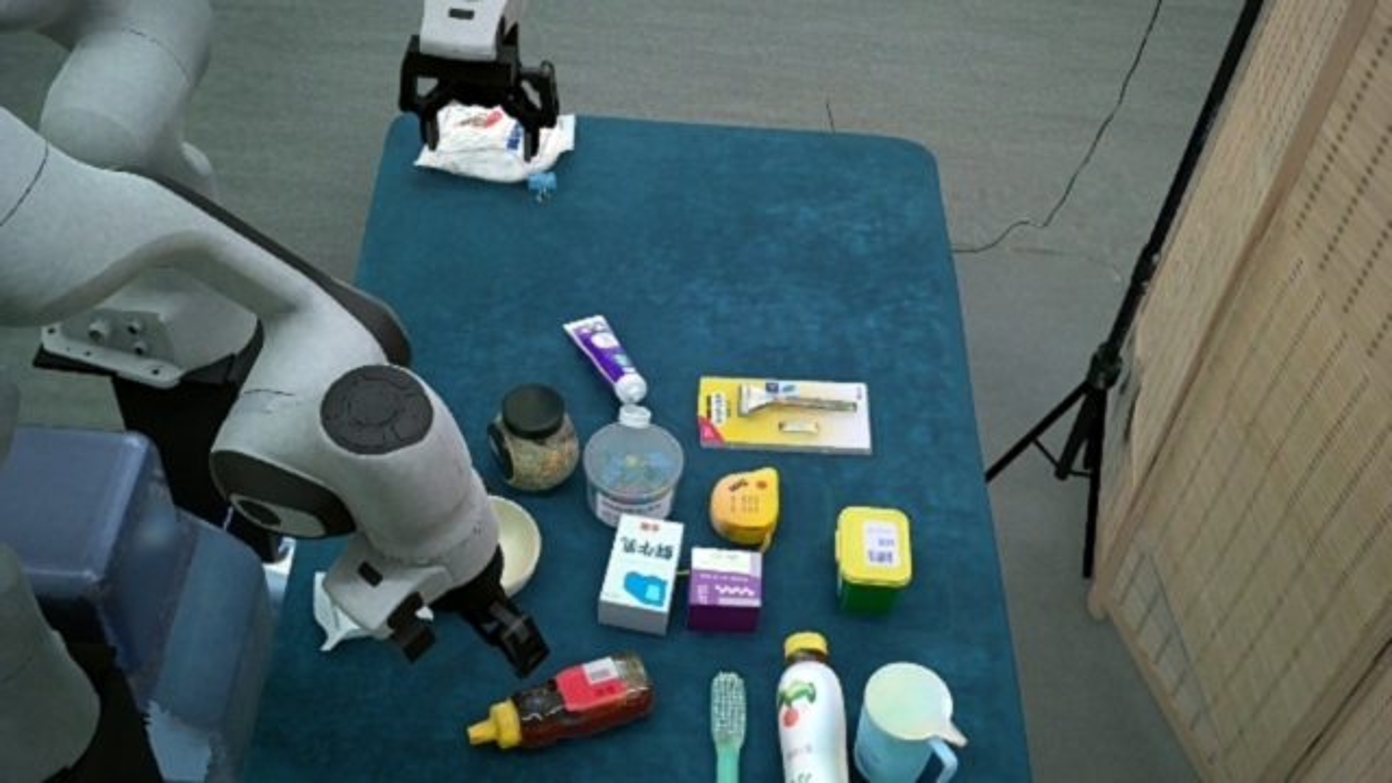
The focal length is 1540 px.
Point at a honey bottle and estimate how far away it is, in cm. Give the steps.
Position in the image: (625, 675)
Edge pixels: (515, 722), (648, 678)
Apparent span = √((648 - 515)² + (722 - 678)²) = 140 px
Physical span ≈ 12.5 cm
Depth = focal length · physical span / apparent span = 1540 · 12.5 / 140 = 137.5 cm
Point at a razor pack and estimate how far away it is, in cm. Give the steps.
Position in the image: (827, 409)
Edge pixels: (698, 411), (869, 419)
Apparent span = √((869 - 698)² + (419 - 411)²) = 171 px
Physical span ≈ 18.7 cm
Depth = focal length · physical span / apparent span = 1540 · 18.7 / 171 = 168.4 cm
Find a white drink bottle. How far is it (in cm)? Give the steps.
Position in the image: (818, 703)
Edge pixels: (779, 717), (843, 714)
Apparent span = √((843 - 779)² + (717 - 714)²) = 64 px
Physical span ≈ 5.8 cm
Depth = focal length · physical span / apparent span = 1540 · 5.8 / 64 = 139.6 cm
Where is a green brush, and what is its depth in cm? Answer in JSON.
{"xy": [734, 703], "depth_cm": 142.5}
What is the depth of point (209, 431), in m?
1.72
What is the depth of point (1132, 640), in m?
2.31
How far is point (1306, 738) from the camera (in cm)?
193.3
